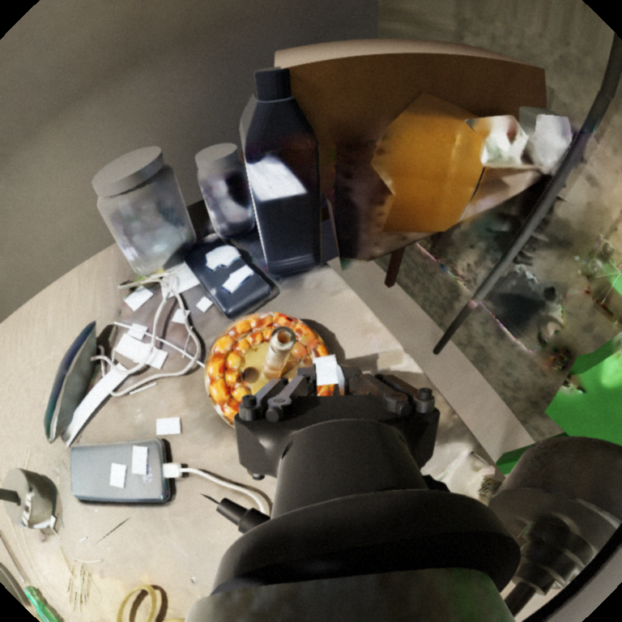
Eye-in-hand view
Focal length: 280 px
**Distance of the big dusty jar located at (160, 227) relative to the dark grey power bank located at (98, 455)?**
About 29.3 cm

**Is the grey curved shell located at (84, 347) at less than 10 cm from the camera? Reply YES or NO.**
NO

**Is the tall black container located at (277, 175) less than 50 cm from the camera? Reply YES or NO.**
YES

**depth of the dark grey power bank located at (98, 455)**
About 22.8 cm

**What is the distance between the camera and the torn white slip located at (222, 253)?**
About 38.3 cm

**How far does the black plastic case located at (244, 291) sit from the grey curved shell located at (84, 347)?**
About 22.6 cm

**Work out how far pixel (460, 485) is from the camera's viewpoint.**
About 20.7 cm

